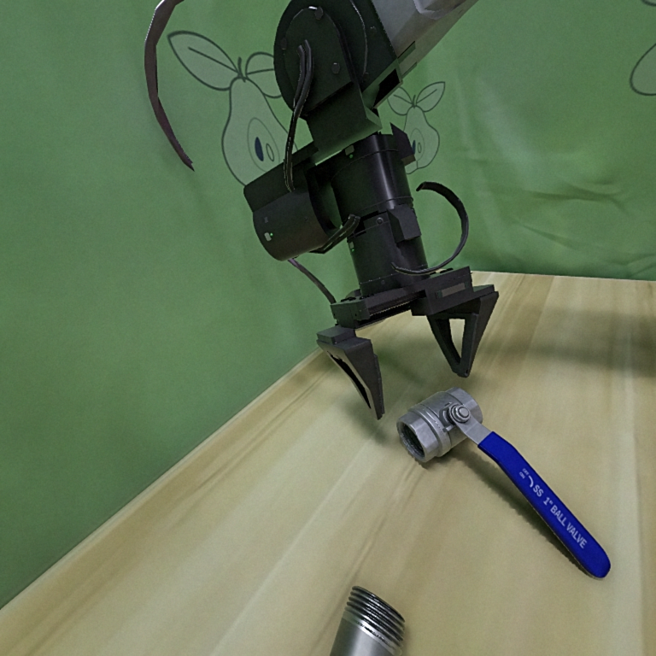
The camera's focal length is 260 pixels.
Operator: Give the depth of the surface at (140, 531) relative to the camera.
(A) 22 cm (B) 12 cm
Robot: A
Operator: Distance from camera: which is greater, the surface at (392, 248) or the surface at (278, 245)?
(A) the surface at (278, 245) (B) the surface at (392, 248)
Robot: A
Operator: Roughly how far is the surface at (278, 245) from the silver ball valve at (427, 419) in the actual scene?
(A) 41 cm (B) 86 cm (C) 19 cm
Robot: C
Operator: How far is the surface at (10, 644) away from the surface at (250, 586)?
(A) 12 cm (B) 17 cm (C) 8 cm (D) 24 cm
Robot: B
Operator: the silver ball valve at (427, 419) further than 30 cm from cam
(A) Yes (B) No
Robot: B
